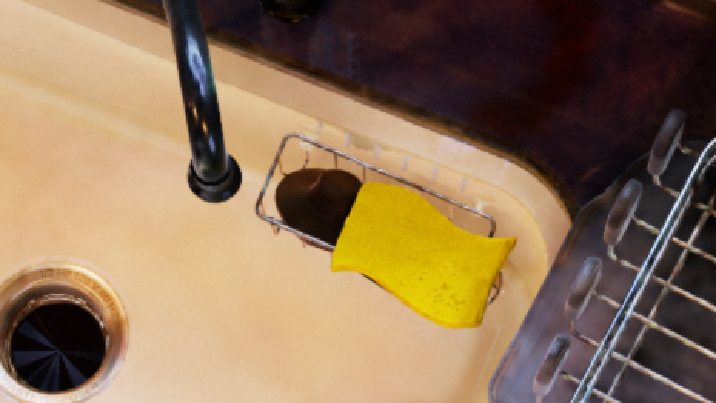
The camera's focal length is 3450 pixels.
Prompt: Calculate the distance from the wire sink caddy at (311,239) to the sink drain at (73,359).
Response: They're about 0.9 feet apart.

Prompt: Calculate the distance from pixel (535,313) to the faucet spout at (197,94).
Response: They're about 1.1 feet apart.

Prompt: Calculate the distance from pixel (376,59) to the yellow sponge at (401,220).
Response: They're about 0.4 feet apart.

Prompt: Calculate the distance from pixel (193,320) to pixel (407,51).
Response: They're about 1.0 feet apart.

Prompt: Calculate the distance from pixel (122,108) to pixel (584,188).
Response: They're about 1.3 feet apart.

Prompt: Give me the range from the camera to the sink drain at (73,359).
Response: 8.8 feet from the camera.

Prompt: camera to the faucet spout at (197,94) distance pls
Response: Roughly 7.1 feet from the viewpoint.

